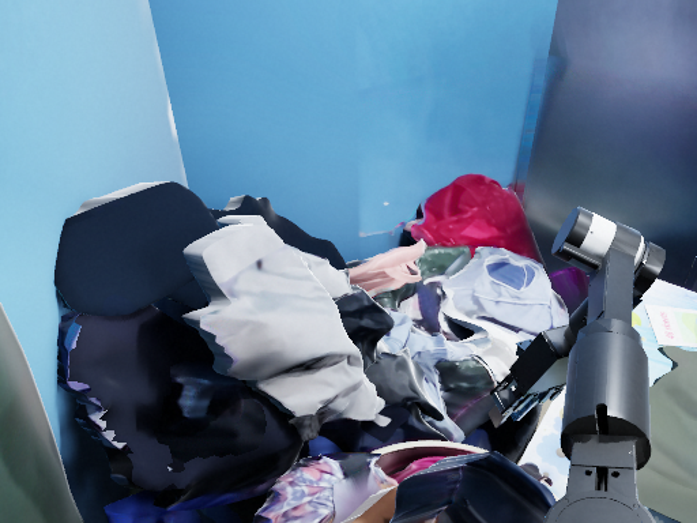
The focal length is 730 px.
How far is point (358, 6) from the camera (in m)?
1.60
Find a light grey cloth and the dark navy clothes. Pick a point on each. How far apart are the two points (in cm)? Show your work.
Light grey cloth: at (279, 316), depth ≈ 102.5 cm
Dark navy clothes: at (125, 230), depth ≈ 117.1 cm
Gap across the image ≈ 29.1 cm
Depth gap = 117.1 - 102.5 = 14.6 cm
Straight-line distance = √(gap across the image² + depth gap²) = √(29.1² + 14.6²) = 32.6 cm
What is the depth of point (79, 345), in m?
1.09
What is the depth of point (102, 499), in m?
1.30
